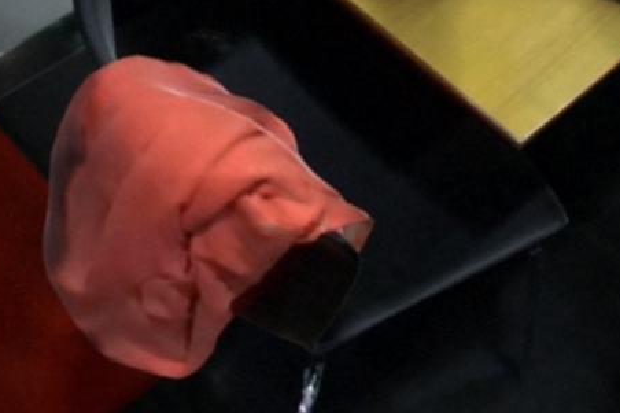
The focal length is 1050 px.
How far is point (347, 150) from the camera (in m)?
1.32
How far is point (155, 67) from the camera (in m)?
0.95
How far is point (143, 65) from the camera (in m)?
0.94
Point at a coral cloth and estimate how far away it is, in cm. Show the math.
Location: (242, 202)
Endpoints: (70, 101), (250, 302)
Size in the image = sqrt((250 - 70)^2 + (302 - 101)^2) = 270 px
True size: about 24.1 cm
Depth = focal length * true size / size in the image = 1050 * 24.1 / 270 = 93.7 cm
